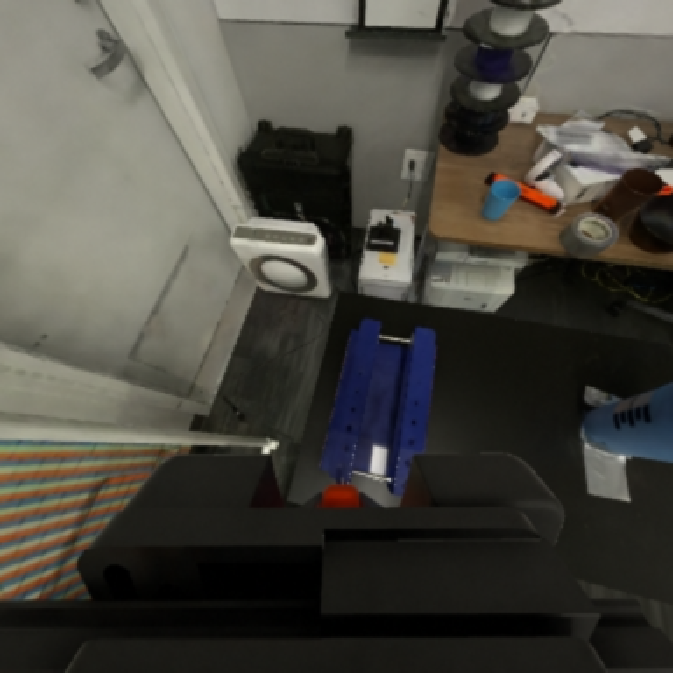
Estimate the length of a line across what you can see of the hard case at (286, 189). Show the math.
Actual span: about 52.4 cm
Endpoints: (245, 189), (352, 190)
Span in the image = sqrt((352 - 245)^2 + (190 - 189)^2) = 107 px
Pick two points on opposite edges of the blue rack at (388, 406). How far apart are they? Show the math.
Actual span: about 12.1 cm
Endpoints: (336, 394), (429, 416)
Span in the image = sqrt((429 - 336)^2 + (416 - 394)^2) = 96 px
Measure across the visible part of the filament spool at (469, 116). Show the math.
Actual span: about 19.4 cm
Endpoints: (445, 113), (507, 123)
Span in the image = sqrt((507 - 445)^2 + (123 - 113)^2) = 63 px
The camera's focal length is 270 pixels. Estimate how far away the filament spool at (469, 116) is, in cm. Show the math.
Depth = focal length * actual span / span in the image = 270 * 19.4 / 63 = 83.1 cm
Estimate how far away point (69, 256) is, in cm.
76.0
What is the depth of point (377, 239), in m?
1.218
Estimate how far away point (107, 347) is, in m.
0.919
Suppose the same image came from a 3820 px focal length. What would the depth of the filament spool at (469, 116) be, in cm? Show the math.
Depth = focal length * actual span / span in the image = 3820 * 19.4 / 63 = 1176.3 cm
